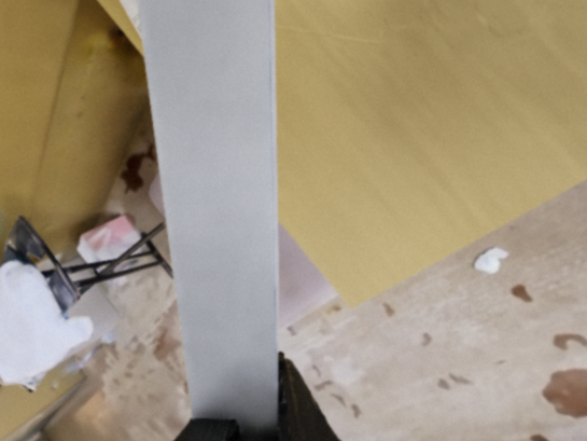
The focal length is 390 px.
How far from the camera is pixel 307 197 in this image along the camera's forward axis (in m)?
0.480

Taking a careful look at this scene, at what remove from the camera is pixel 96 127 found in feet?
5.018

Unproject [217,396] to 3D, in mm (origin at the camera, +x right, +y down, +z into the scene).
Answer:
(-12, 28, 62)

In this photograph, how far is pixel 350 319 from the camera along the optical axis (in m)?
1.517

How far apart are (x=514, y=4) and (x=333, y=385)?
166.4cm

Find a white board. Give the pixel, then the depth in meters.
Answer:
[190,45], 0.042 meters

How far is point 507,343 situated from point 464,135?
109.3 centimetres

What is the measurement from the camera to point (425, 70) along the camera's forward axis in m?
0.358

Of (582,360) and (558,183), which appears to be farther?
(582,360)

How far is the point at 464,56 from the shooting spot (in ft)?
1.109

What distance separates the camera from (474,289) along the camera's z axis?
121.3 centimetres

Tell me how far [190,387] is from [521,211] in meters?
0.375

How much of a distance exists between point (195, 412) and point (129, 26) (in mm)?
592

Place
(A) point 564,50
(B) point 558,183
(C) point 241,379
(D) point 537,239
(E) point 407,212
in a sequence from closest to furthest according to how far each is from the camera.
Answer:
(C) point 241,379 → (A) point 564,50 → (B) point 558,183 → (E) point 407,212 → (D) point 537,239

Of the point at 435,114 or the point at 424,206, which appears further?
the point at 424,206

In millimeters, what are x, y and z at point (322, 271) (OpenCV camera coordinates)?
(37, 66, 511)

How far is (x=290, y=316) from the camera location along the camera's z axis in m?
1.086

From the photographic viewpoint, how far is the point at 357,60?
0.386m
